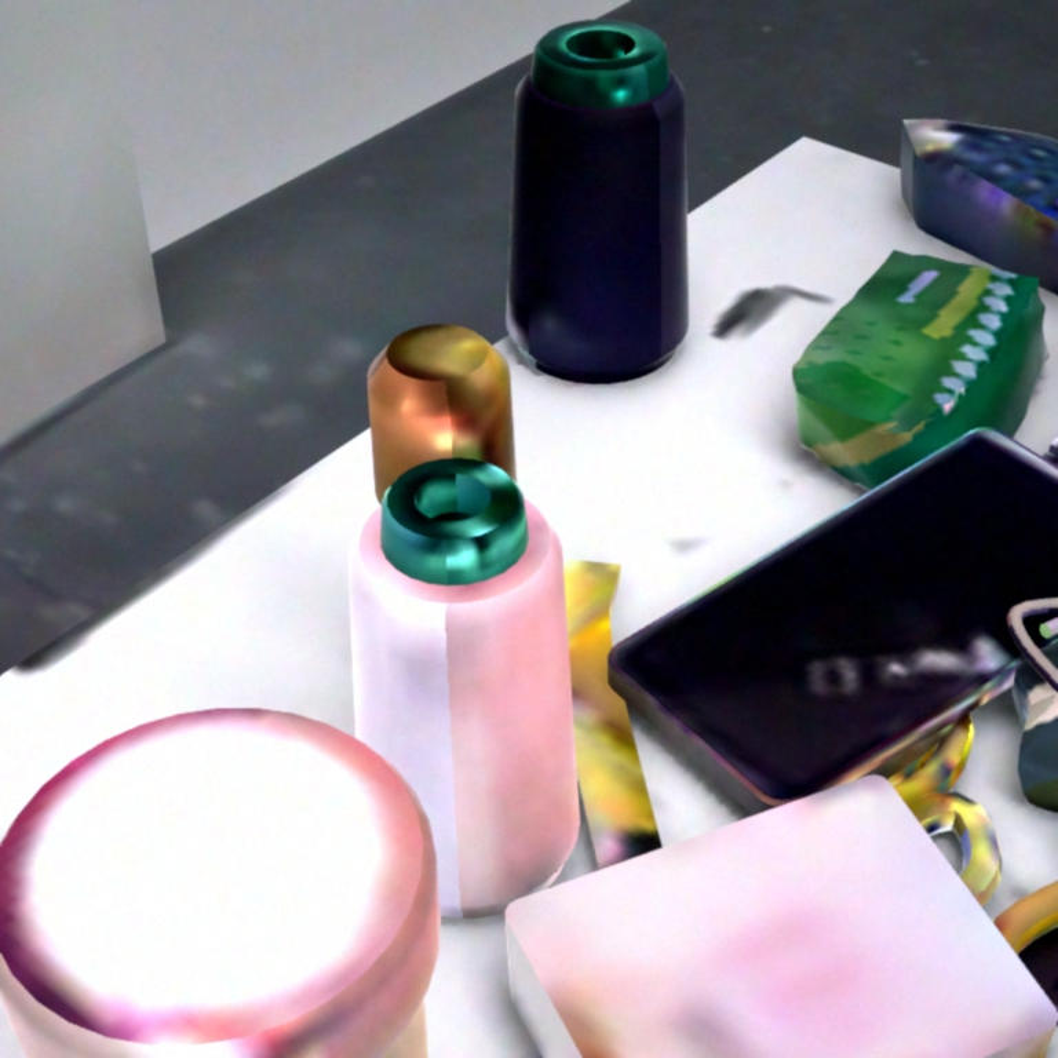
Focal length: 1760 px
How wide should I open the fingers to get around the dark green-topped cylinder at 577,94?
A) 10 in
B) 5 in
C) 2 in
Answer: C
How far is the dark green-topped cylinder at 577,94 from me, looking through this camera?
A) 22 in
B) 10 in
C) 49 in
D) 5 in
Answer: A
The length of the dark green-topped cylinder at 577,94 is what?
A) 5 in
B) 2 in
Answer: A
